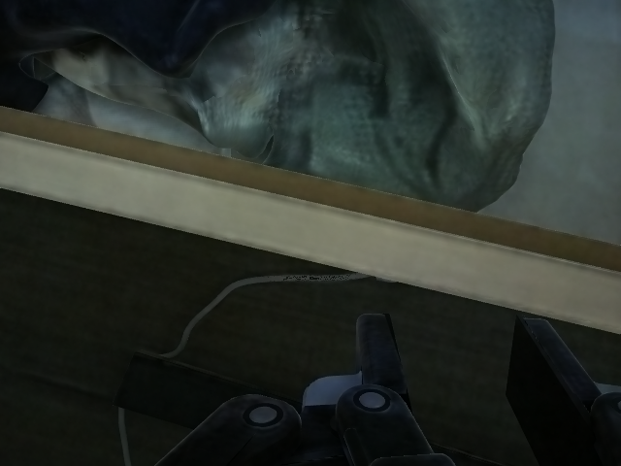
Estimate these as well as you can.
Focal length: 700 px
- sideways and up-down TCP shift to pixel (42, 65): 8.0 inches left, 1.8 inches up
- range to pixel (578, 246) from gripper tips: 4.9 inches
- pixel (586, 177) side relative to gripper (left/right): Right
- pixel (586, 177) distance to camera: 15.6 inches
